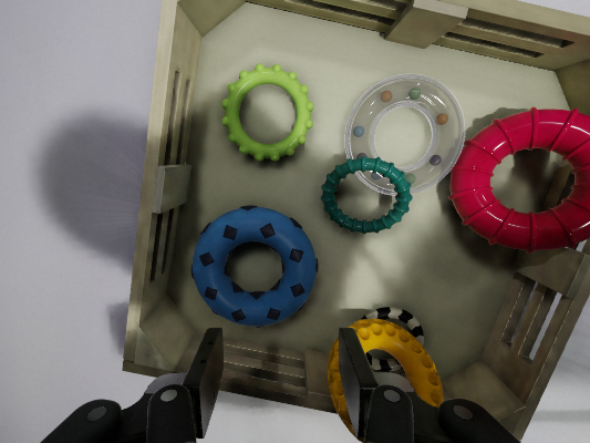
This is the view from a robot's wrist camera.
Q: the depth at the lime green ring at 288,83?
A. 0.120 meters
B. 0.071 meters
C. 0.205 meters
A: C.
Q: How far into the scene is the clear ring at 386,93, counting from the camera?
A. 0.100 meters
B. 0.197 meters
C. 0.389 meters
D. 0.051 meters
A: B.
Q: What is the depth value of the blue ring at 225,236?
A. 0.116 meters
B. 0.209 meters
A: B.
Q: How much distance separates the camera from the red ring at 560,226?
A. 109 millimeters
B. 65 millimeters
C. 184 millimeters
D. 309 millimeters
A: C.
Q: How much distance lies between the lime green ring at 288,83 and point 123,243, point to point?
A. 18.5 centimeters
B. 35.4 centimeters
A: A.
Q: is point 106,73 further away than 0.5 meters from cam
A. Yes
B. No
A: B.
